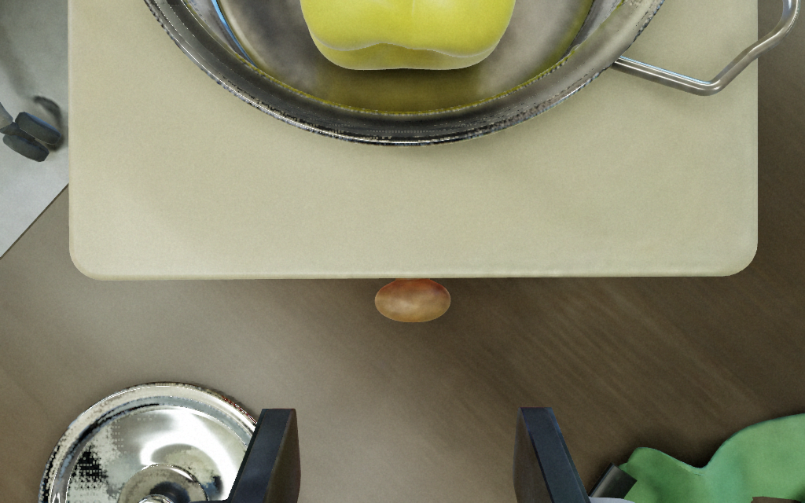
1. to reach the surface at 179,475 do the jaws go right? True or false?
False.
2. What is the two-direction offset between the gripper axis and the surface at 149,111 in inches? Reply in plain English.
Move 2.2 inches to the left and 2.9 inches up to align with the surface at 149,111.
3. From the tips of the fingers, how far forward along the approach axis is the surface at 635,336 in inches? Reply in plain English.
About 3.7 inches.
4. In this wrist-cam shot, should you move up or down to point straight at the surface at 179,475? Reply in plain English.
Camera frame says down.
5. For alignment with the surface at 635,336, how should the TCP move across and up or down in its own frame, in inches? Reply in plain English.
The alignment correction needed for the surface at 635,336 in gripper coordinates is 3.6 inches to the right and 0.8 inches down.
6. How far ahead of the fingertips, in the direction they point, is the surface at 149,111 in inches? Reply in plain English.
Still 0.4 inches.
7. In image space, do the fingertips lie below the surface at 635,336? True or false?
True.
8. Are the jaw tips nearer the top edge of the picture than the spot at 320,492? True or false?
True.
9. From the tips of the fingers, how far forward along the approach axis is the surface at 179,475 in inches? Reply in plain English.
2.9 inches from the fingertips.
